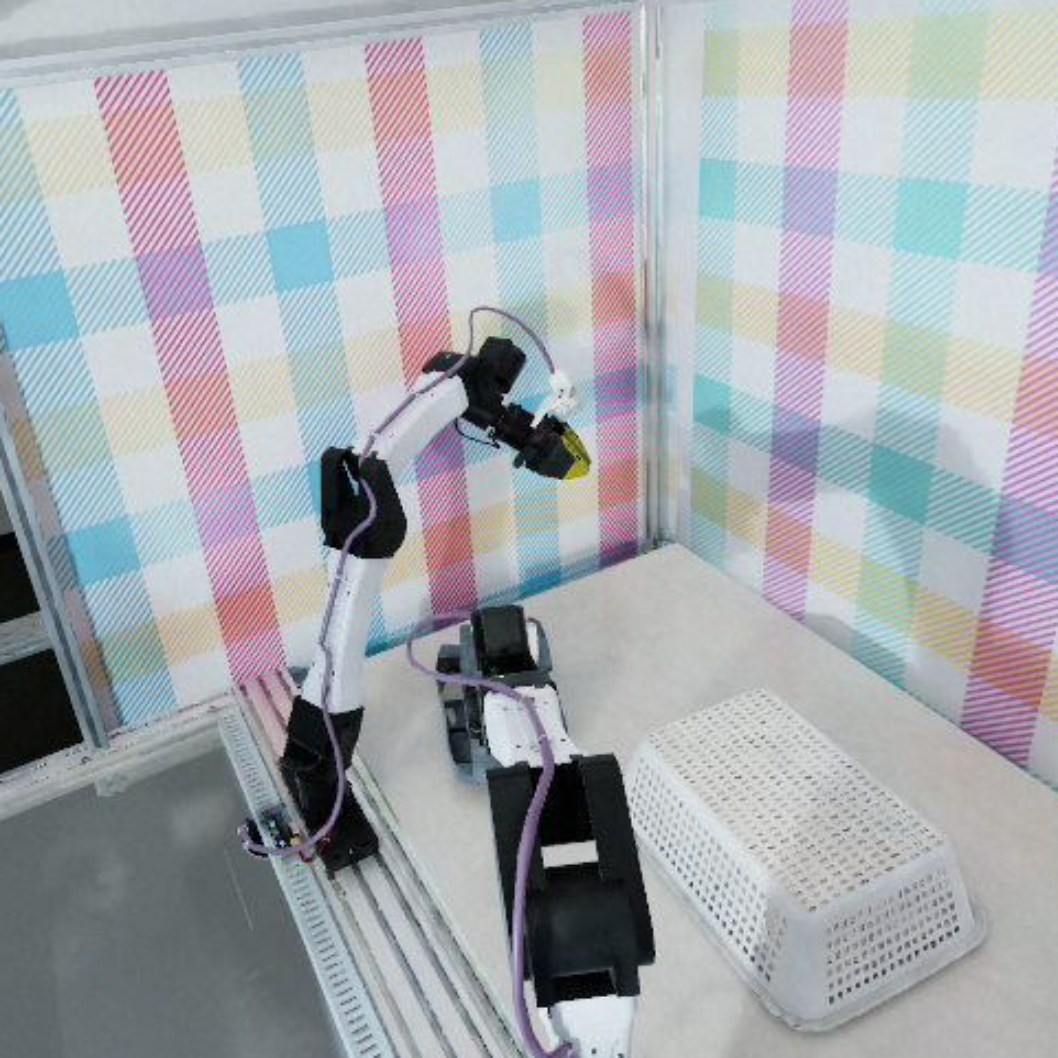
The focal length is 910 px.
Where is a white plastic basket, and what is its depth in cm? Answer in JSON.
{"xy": [803, 995], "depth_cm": 86.6}
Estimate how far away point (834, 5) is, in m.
1.092
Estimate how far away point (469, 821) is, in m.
1.133
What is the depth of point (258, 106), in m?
1.163
